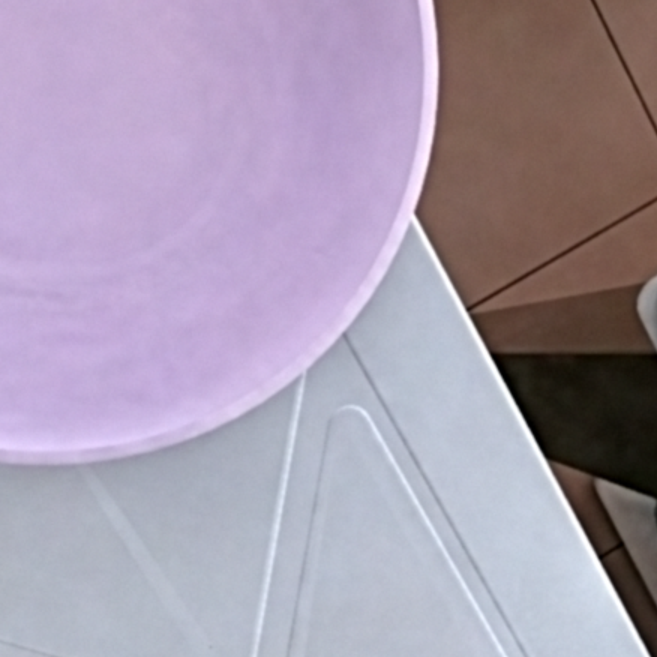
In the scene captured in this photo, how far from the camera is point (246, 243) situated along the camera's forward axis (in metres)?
0.26

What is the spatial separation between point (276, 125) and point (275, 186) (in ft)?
0.05

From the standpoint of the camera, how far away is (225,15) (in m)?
0.26

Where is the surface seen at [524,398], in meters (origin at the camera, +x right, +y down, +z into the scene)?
(0.100, 0.036, 0.514)

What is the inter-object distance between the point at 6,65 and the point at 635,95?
903 millimetres

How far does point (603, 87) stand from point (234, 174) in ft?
2.87

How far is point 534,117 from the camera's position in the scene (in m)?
1.05

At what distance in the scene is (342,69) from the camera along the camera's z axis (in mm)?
245

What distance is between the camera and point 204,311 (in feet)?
0.83

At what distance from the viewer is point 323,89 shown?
0.25 metres

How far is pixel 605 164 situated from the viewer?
105.5 centimetres

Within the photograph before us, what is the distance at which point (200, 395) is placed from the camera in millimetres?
224

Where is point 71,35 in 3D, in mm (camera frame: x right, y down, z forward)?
(-59, -67, 263)

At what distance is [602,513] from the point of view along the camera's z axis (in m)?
1.05

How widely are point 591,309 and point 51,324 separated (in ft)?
0.96

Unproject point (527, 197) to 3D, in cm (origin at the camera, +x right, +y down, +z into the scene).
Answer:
(20.3, -13.0, 104.9)
